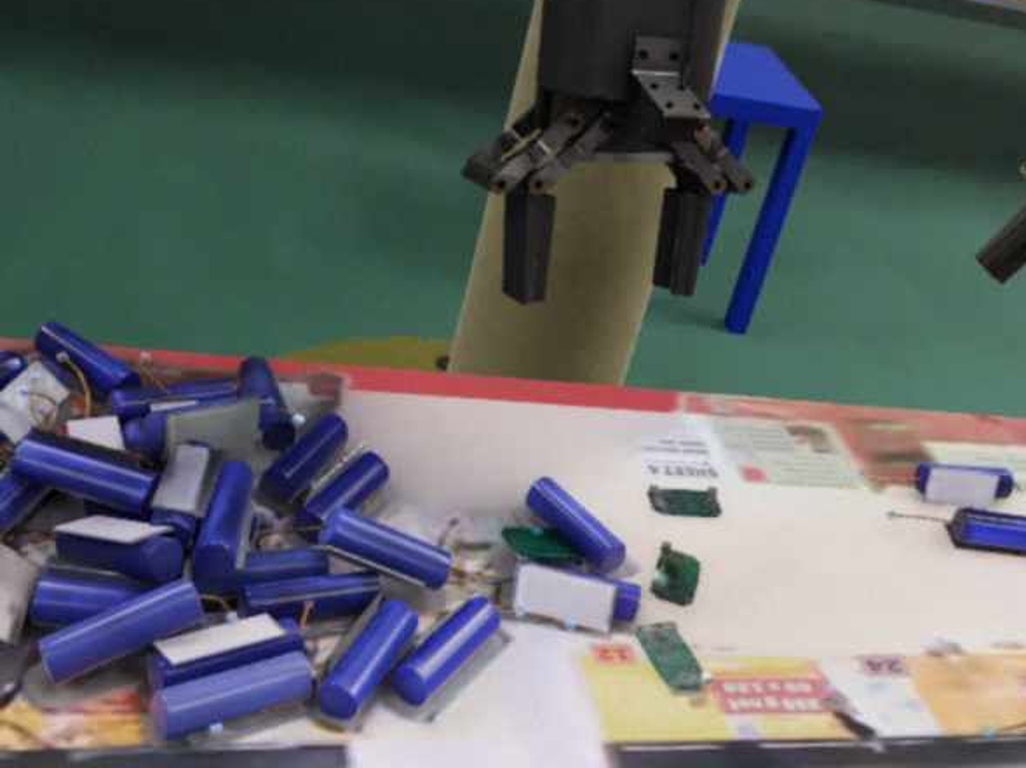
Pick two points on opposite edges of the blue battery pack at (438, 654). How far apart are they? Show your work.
True span ≈ 6.5 cm
Edges: (397, 696), (491, 602)
Apparent span = √((491 − 397)² + (696 − 602)²) = 133 px
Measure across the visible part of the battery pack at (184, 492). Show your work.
True span ≈ 2.4 cm
Edges: (160, 484), (208, 501)
Apparent span = √((208 − 160)² + (501 − 484)²) = 51 px
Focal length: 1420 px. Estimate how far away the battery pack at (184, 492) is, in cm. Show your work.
Distance = focal length × true span ÷ apparent span = 1420 × 2.4 ÷ 51 = 66.8 cm
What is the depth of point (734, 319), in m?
2.621
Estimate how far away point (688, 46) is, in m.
0.691
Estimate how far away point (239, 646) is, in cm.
60.7
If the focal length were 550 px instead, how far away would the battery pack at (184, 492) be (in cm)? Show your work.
Distance = focal length × true span ÷ apparent span = 550 × 2.4 ÷ 51 = 25.9 cm
